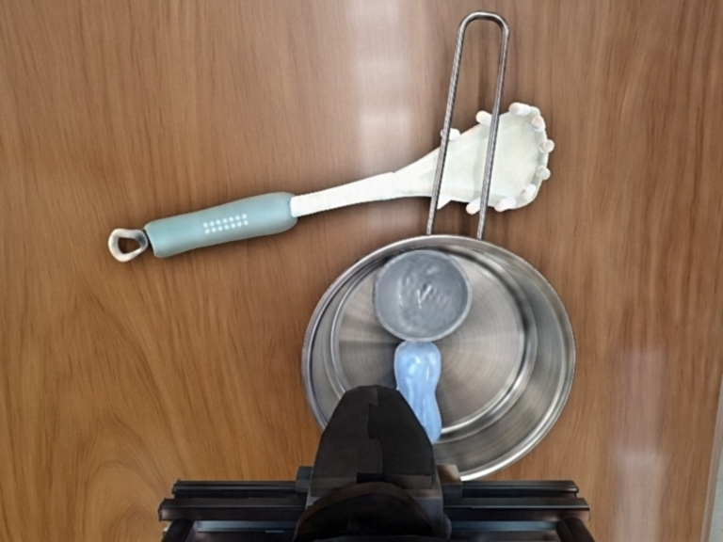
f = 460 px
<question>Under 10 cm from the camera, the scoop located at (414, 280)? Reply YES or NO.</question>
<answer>NO.</answer>
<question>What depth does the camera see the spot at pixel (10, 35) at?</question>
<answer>16.9 cm.</answer>
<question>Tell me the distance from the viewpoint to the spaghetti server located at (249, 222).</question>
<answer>17.2 cm.</answer>
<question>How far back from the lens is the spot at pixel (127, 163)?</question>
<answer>17.9 cm.</answer>
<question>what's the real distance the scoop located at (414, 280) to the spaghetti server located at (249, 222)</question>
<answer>6.7 cm.</answer>
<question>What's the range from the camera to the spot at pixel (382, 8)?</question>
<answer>16.5 cm.</answer>
